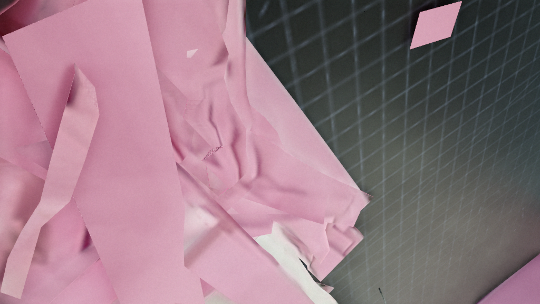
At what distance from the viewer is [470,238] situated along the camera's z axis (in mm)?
296

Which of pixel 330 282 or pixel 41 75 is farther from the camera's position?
pixel 330 282

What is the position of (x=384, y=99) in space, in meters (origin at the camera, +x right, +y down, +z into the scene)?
(0.036, -0.017, 0.164)

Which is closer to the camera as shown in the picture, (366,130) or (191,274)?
(191,274)

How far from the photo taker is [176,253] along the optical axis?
119 mm

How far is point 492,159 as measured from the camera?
0.245 metres

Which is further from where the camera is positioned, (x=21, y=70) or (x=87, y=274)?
(x=87, y=274)

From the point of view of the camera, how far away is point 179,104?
0.373 feet

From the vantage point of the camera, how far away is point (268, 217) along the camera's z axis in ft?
0.522

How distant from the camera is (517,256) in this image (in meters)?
0.386

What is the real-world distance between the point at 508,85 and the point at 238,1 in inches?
5.66

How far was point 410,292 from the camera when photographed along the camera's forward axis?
0.291m

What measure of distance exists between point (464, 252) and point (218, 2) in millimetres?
256

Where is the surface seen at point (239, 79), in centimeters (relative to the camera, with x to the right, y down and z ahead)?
(-0.7, -1.7, 12.0)

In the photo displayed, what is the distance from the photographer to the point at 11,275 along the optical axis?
93mm

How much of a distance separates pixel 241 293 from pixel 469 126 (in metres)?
0.119

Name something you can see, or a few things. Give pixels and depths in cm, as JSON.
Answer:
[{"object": "pink paper offcut", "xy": [65, 182], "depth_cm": 8.0}, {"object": "small pink paper scrap", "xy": [428, 24], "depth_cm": 14.9}]
